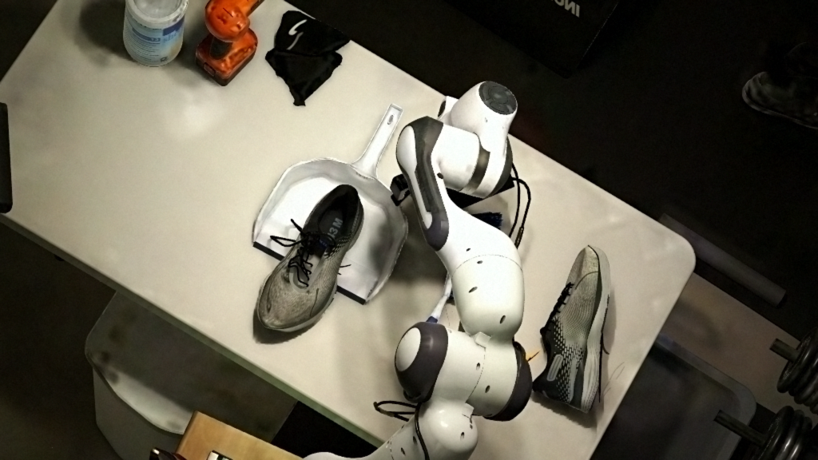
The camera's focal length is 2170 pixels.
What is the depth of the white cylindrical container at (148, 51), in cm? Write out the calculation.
Physical size ≈ 10.4 cm
Edges: (123, 31), (182, 43)
Apparent size = √((182 - 123)² + (43 - 31)²) = 60 px
Distance from the camera = focal length · physical size / apparent size = 2170 · 10.4 / 60 = 376.1 cm
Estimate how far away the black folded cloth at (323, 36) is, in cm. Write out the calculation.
Physical size ≈ 12.9 cm
Edges: (278, 28), (349, 41)
Apparent size = √((349 - 278)² + (41 - 28)²) = 72 px
Distance from the camera = focal length · physical size / apparent size = 2170 · 12.9 / 72 = 388.8 cm
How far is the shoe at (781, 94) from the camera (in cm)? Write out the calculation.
Physical size ≈ 9.9 cm
Edges: (779, 118), (784, 75)
Apparent size = √((784 - 779)² + (118 - 75)²) = 43 px
Distance from the camera = focal length · physical size / apparent size = 2170 · 9.9 / 43 = 499.6 cm
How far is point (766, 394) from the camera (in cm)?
476.5
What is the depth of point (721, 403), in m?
4.47
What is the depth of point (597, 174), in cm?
483.9
